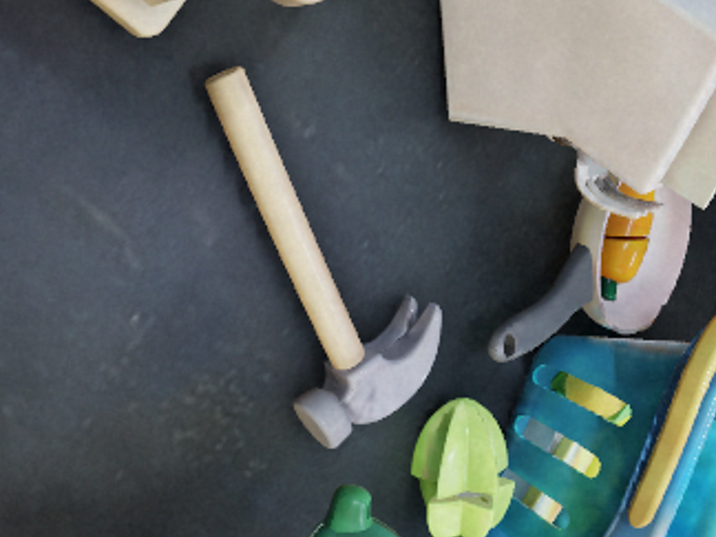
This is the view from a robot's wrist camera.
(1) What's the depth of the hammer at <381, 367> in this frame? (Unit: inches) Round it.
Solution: 11 inches
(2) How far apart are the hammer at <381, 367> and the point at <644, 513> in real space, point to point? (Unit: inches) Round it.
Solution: 5 inches
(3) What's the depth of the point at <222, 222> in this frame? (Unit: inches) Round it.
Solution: 9 inches
